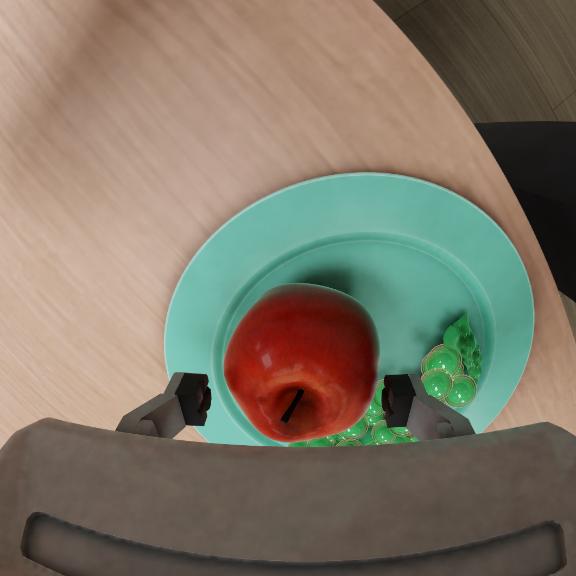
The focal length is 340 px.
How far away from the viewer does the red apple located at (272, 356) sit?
11.9cm
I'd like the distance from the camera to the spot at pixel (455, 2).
59.0cm
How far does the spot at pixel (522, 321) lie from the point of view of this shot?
18.2cm
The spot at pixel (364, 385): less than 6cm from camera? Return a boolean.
False
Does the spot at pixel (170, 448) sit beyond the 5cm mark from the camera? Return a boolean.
True
